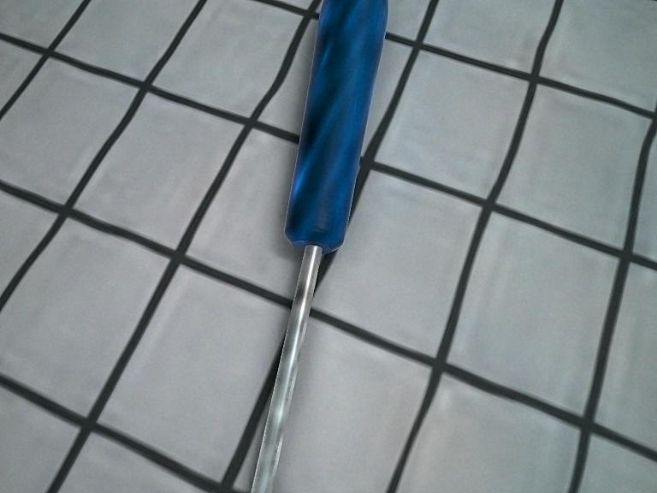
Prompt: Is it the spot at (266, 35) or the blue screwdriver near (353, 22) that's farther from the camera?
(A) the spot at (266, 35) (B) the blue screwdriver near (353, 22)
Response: (A) the spot at (266, 35)

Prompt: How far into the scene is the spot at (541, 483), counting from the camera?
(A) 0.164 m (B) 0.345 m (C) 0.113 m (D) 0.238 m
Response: (C) 0.113 m

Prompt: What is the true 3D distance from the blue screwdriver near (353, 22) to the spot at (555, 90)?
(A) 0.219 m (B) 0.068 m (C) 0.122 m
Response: (B) 0.068 m

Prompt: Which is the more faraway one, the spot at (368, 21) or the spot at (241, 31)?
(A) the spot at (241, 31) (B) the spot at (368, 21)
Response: (A) the spot at (241, 31)

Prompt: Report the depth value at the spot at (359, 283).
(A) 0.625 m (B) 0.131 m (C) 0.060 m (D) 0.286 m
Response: (B) 0.131 m

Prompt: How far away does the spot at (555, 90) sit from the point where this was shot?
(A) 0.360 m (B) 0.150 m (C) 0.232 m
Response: (B) 0.150 m

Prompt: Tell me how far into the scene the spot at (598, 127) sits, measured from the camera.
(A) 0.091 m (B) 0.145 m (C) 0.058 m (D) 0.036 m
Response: (B) 0.145 m

